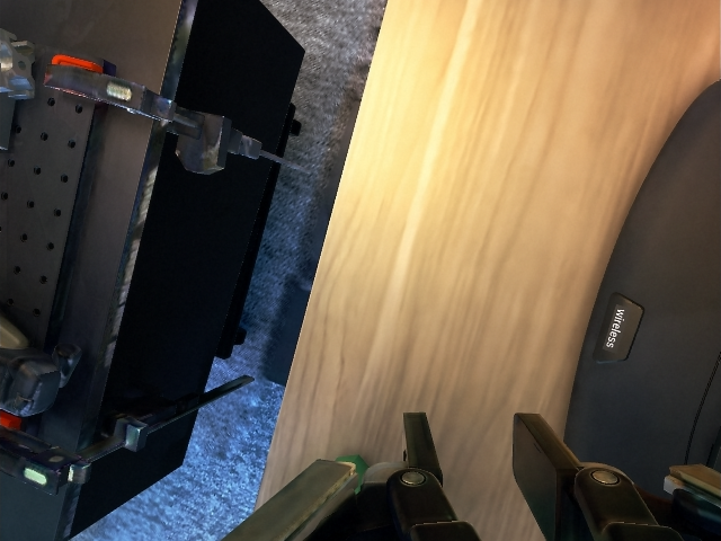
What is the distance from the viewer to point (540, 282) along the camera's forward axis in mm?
313

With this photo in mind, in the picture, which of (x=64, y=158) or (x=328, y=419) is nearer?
(x=328, y=419)

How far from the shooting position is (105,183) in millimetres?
382

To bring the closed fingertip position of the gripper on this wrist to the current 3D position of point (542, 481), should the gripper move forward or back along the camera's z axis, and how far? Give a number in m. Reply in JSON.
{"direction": "back", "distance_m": 0.029}

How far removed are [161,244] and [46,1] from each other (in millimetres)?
206

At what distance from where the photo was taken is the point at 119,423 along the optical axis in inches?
16.51

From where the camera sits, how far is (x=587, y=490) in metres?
0.108

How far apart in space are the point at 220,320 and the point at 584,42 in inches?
19.47

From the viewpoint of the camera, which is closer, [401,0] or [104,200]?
[401,0]

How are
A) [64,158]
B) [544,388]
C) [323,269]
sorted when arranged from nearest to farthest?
[544,388] → [323,269] → [64,158]

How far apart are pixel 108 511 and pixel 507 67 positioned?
56.5cm

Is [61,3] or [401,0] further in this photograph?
[61,3]

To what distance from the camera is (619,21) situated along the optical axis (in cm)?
29.9

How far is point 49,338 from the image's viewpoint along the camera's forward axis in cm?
38.7

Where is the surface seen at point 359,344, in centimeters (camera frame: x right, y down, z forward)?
(0.0, 4.9, 34.2)

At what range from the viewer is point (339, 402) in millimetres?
347

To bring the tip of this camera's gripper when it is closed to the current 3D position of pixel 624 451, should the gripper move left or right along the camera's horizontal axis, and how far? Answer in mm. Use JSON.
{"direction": "right", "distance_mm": 110}

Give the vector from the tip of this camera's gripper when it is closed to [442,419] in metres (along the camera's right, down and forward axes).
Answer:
(0.019, 0.043, 0.171)

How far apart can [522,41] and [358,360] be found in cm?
22.3

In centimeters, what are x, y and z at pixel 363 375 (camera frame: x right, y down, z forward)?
(0.2, 7.0, 34.2)

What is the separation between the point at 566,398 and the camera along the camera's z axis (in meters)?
0.311

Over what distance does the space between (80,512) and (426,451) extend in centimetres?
50.0

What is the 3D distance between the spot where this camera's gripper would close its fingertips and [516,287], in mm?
174

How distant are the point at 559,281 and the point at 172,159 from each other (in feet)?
1.098

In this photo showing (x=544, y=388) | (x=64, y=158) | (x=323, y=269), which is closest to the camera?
(x=544, y=388)

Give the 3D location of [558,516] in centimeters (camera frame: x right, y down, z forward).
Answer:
(4.6, 5.8, 12.1)

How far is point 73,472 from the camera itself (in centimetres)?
35.9
